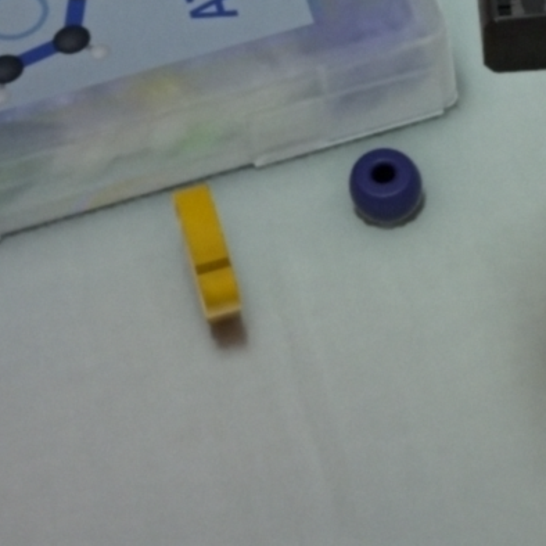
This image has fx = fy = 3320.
> What's the distance to the purple bead near (395,196) from the camera position, in m? Number only.
1.3
> Width of the purple bead near (395,196) greater than 0.07 meters? True or false?
false
